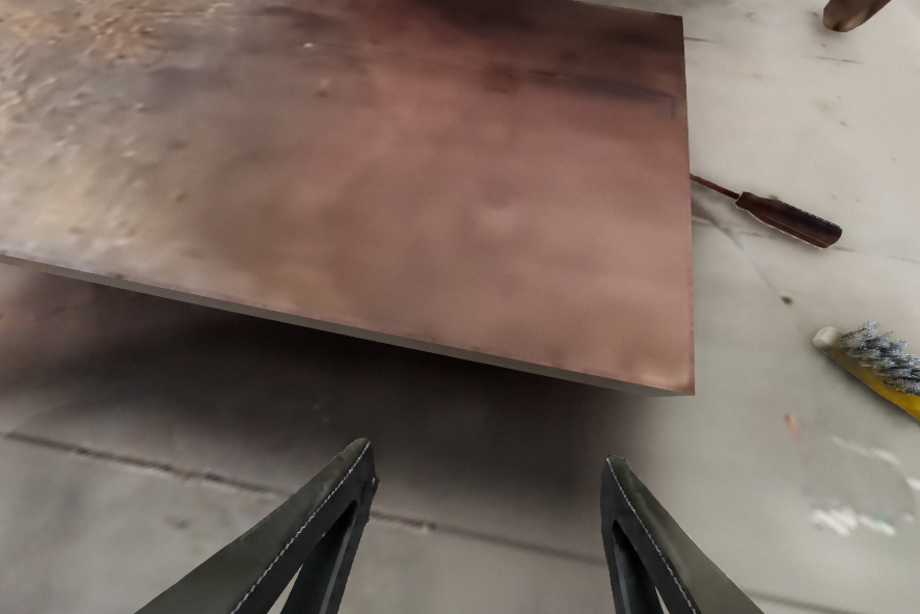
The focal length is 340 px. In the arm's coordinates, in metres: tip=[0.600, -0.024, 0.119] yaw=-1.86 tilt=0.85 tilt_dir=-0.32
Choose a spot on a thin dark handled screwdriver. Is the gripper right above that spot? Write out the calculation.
Thin dark handled screwdriver: pixel (763, 210)
Where the gripper would land: (483, 452)
Error right in the picture: about 0.152 m
Error up in the picture: about 0.138 m
Picture right, in the arm's axes = (cos(yaw), sin(yaw)) = (cos(-1.86), sin(-1.86)) = (-0.285, -0.958)
Picture up, in the arm's axes = (-sin(yaw), cos(yaw)) = (0.958, -0.285)
Move = error right * picture right + error up * picture up = 0.152 * (-0.285, -0.958) + 0.138 * (0.958, -0.285) = (0.089, -0.185) m
New position = tip + move = (0.600, -0.024) + (0.089, -0.185) = (0.689, -0.209) m
Distance to move = sqrt(0.089^2 + (-0.185)^2) = 0.205 m
Lined up (within 0.02 m)? 0.205 >= 0.02, so no
